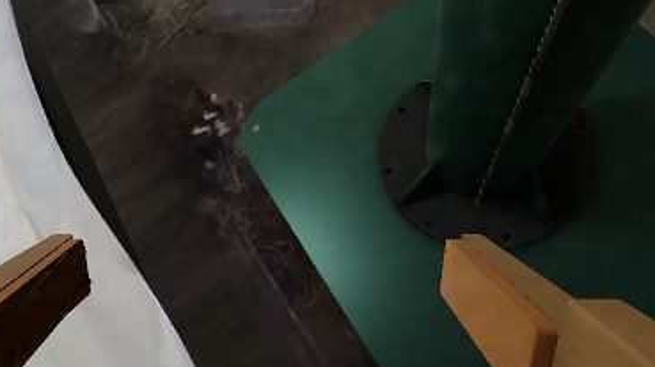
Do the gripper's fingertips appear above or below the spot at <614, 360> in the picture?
Above.

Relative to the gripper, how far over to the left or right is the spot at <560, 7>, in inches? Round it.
6 inches to the right.

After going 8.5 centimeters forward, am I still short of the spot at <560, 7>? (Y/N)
Y.

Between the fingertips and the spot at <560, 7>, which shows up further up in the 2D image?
The spot at <560, 7>.

